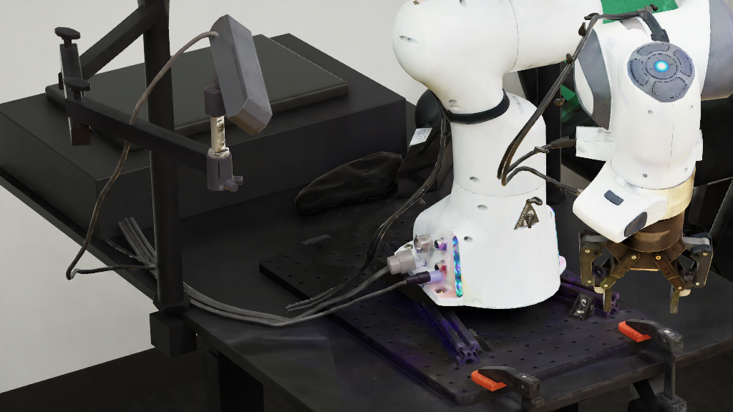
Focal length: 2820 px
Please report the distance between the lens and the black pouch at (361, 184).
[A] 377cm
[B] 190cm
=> A
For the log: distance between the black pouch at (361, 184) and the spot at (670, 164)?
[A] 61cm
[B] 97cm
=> B
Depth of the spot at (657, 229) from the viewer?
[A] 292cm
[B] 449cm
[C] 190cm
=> A
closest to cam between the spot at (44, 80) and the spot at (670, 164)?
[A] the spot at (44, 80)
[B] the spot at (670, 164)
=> B
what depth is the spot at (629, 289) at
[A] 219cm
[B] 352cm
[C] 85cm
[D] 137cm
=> B
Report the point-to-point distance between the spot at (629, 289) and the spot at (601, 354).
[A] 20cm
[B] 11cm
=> A
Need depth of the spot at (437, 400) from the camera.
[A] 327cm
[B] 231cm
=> A
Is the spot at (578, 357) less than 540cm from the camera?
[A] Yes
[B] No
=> A
